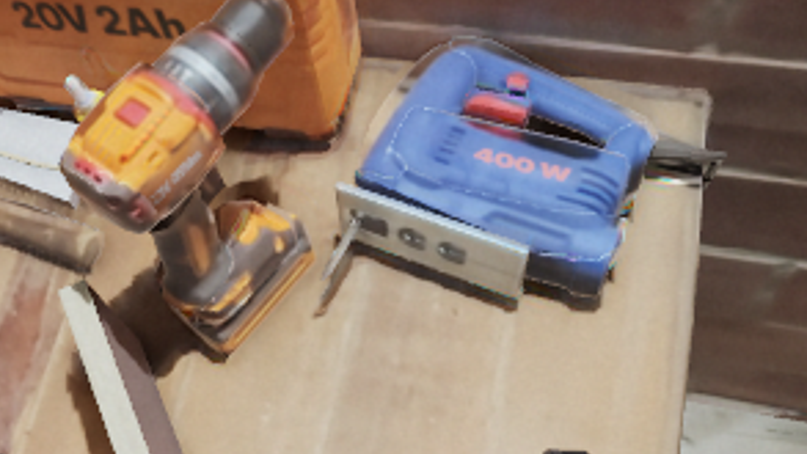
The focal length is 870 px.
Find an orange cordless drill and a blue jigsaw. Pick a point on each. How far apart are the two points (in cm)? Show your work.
Orange cordless drill: pixel (150, 138), depth ≈ 46.1 cm
Blue jigsaw: pixel (455, 210), depth ≈ 61.6 cm
Gap in the image plane ≈ 19.2 cm
Depth gap = 61.6 - 46.1 = 15.5 cm
Total distance = √(gap in the image plane² + depth gap²) = √(19.2² + 15.5²) = 24.7 cm
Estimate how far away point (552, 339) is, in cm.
62.0
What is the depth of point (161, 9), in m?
0.60
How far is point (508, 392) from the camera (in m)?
0.61
